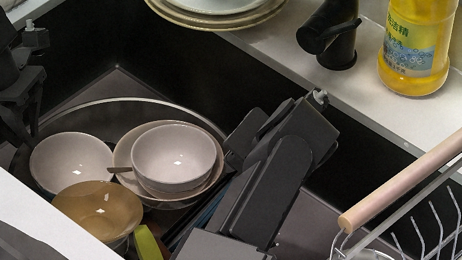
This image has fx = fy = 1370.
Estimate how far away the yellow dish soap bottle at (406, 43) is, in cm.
166.1
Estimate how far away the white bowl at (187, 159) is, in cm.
180.0
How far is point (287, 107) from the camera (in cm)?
150.0
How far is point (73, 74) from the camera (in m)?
1.967
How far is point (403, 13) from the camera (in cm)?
164.4
